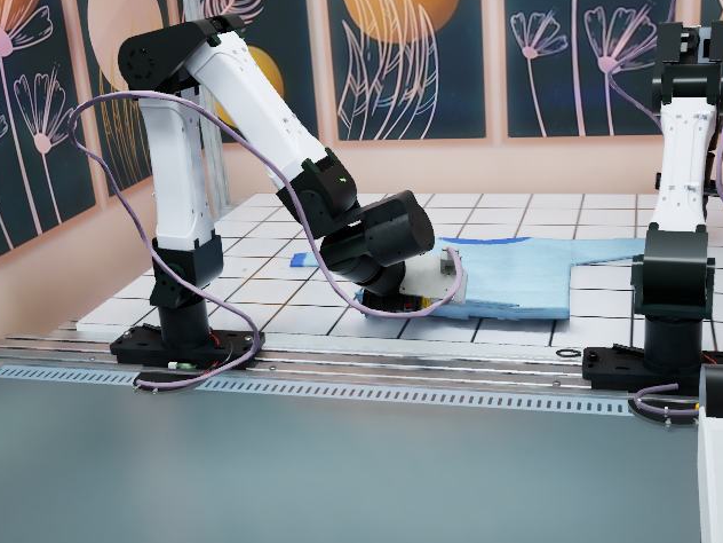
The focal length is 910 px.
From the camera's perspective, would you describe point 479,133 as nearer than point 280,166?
No

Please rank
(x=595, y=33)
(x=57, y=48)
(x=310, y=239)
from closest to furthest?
(x=310, y=239)
(x=57, y=48)
(x=595, y=33)

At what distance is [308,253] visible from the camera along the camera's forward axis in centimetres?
156.3

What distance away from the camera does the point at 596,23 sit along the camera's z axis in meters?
1.681

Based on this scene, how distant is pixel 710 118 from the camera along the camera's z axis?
3.573 ft

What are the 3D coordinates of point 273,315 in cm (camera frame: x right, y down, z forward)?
(-12.7, 6.4, 133.1)

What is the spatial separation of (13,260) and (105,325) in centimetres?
17.0

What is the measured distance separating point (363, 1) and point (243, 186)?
482 mm

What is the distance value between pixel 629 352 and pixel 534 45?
2.787ft

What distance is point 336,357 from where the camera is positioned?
1.184 meters

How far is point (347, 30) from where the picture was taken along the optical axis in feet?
5.948

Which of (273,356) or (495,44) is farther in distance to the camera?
(495,44)

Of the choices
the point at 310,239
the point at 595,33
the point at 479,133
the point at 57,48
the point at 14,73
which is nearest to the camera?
the point at 310,239

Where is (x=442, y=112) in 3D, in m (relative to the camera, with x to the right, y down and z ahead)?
(0.161, -0.317, 1.819)

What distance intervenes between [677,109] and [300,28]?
0.942 metres

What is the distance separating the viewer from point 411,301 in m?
1.113

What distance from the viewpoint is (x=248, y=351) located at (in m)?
1.166

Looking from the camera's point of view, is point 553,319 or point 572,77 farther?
point 572,77

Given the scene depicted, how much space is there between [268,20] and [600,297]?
94.1 centimetres

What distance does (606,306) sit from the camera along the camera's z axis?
1265 mm

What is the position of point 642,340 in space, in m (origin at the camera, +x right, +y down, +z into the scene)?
(0.355, 0.088, 1.156)

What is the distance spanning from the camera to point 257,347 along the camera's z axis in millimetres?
1188

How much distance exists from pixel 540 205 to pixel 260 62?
649 millimetres
